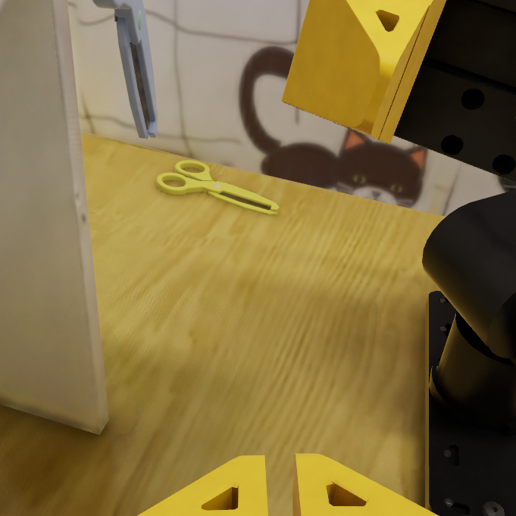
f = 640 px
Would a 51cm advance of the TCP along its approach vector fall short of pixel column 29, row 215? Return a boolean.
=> false
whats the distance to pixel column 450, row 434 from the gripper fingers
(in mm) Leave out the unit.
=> 333
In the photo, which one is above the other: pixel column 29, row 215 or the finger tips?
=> pixel column 29, row 215
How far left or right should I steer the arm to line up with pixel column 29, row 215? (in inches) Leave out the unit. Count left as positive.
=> 4.5
